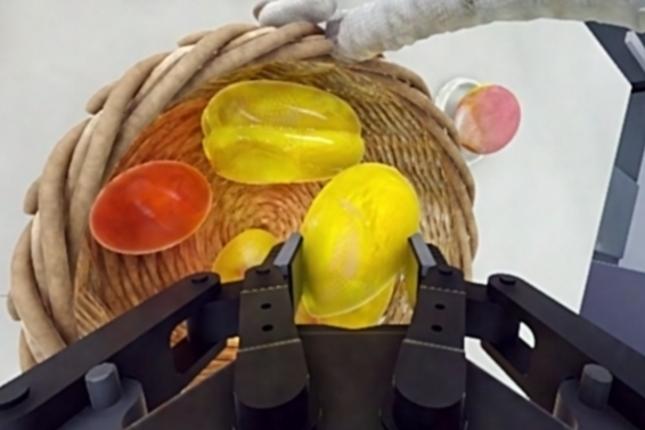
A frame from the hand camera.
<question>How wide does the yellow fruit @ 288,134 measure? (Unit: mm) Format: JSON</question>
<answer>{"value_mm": 52}</answer>
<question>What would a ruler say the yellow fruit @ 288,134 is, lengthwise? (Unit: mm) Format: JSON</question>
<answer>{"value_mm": 82}</answer>
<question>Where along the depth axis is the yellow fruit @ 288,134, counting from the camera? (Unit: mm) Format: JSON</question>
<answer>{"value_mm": 169}</answer>
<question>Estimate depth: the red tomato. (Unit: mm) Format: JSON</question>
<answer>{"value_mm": 145}</answer>
